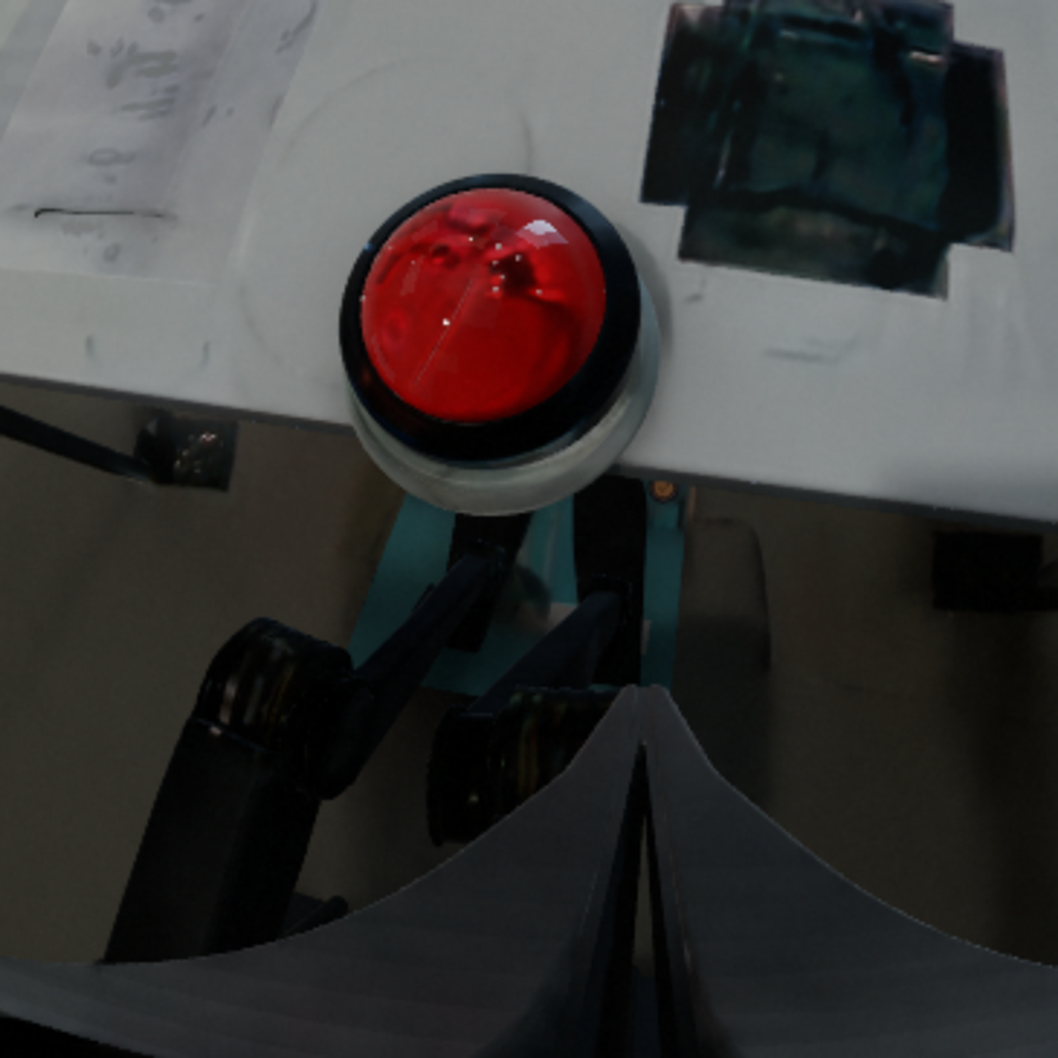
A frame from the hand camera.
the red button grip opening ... 10.9 centimeters.
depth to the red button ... 24.2 centimeters.
